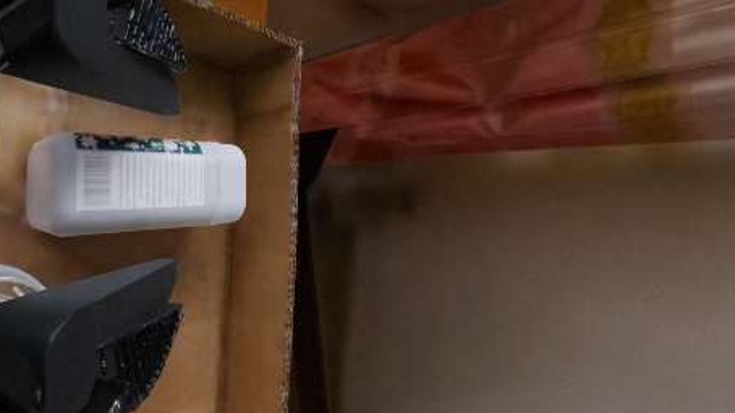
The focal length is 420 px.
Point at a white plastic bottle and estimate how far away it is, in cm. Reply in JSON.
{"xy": [170, 180], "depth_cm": 18.1}
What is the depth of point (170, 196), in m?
0.18
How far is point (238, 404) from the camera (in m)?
0.25
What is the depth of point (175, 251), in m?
0.24
